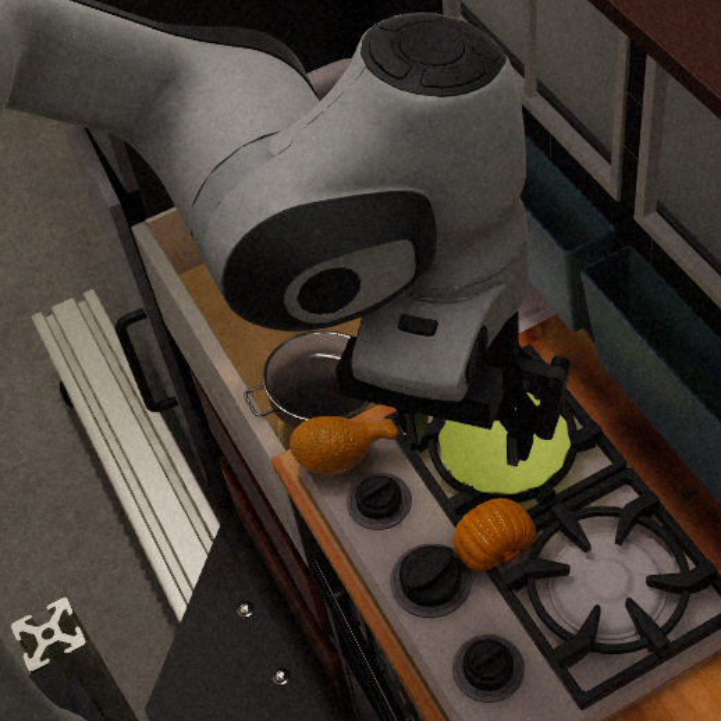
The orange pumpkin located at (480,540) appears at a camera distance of 1.00 m.
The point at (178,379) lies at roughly 1.54 m from the camera.
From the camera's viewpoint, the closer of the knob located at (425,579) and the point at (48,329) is the knob located at (425,579).
